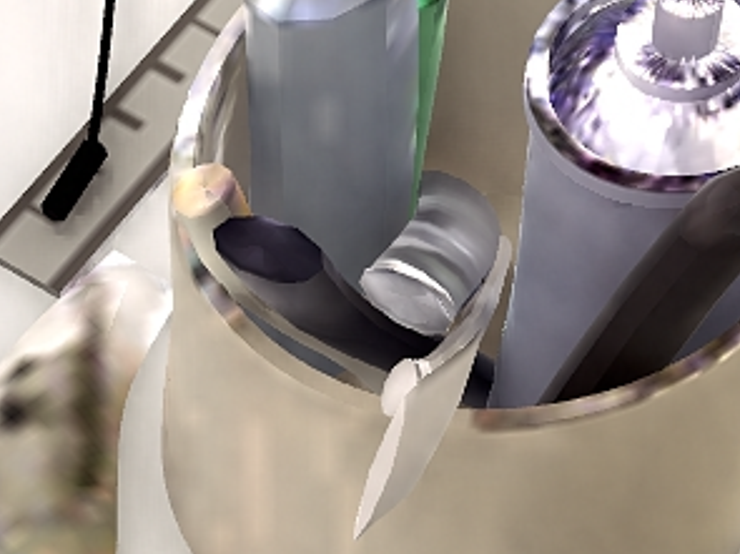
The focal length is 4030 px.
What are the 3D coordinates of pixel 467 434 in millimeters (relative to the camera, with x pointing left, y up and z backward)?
(-13, -21, -524)

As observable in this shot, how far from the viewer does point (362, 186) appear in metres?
0.57

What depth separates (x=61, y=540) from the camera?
0.60 meters

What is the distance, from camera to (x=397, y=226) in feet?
1.93

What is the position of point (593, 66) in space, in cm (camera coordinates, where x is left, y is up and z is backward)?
(-2.9, 2.7, -52.4)

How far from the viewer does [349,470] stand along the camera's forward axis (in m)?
0.54

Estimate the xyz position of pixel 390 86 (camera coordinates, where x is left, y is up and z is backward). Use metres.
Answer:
(-0.003, 0.026, -0.554)

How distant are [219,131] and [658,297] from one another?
8.1cm

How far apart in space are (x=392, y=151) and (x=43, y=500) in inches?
3.13

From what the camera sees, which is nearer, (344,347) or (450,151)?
(344,347)

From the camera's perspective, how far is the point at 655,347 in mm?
523

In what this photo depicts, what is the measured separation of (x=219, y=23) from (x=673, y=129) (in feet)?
0.51

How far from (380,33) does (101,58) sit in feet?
0.35

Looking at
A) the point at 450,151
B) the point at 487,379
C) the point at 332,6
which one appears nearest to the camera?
the point at 332,6

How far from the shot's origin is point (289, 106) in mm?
552

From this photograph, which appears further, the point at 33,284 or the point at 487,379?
the point at 33,284

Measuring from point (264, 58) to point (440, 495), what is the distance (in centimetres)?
6.4

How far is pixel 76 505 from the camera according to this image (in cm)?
60.1

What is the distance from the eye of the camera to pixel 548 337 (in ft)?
1.83

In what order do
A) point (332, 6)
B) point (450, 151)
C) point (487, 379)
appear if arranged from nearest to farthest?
1. point (332, 6)
2. point (487, 379)
3. point (450, 151)

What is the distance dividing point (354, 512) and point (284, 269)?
0.06m

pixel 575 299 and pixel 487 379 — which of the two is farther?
pixel 487 379

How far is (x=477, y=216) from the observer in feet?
1.96
